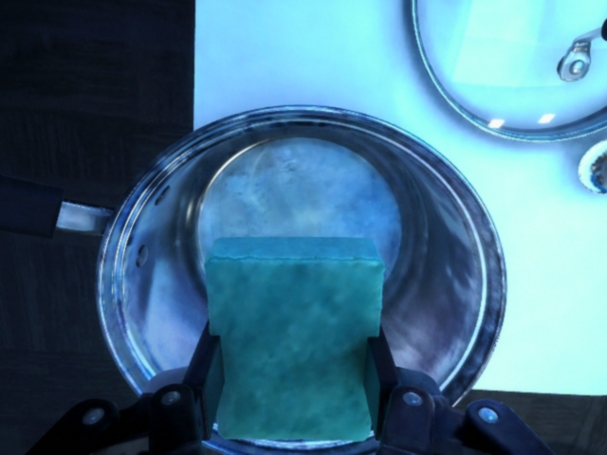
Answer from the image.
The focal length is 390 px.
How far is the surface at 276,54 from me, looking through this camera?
around 0.229 m
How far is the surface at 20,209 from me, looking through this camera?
around 0.150 m
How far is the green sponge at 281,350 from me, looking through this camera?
around 0.141 m
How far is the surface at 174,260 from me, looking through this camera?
around 0.246 m
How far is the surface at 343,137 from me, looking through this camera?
around 0.236 m
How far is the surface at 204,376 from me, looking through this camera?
around 0.118 m
